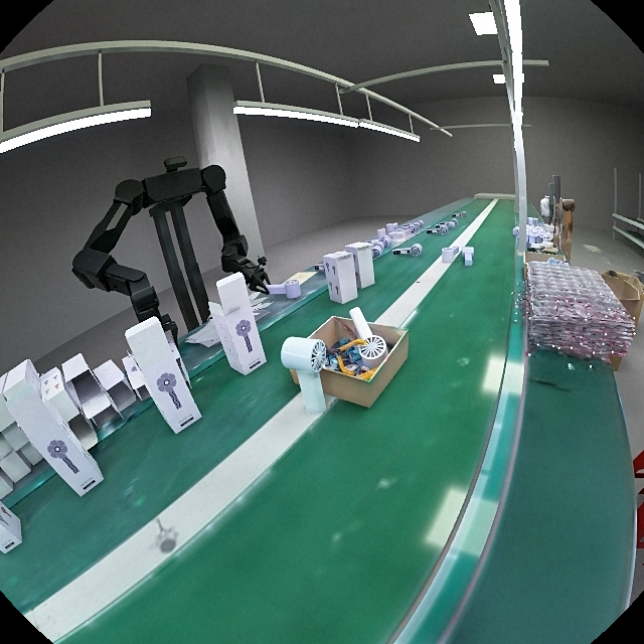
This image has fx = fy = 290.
would the white carton @ (x=346, y=279) be more than 4 centimetres across
Yes or no?
Answer: yes
Please tell me the depth of the brown box @ (x=359, y=389) as seen from the camera.
Answer: I'd say 51.0 centimetres.
How long is the white carton @ (x=346, y=279)?
Answer: Maybe 17.8 centimetres.
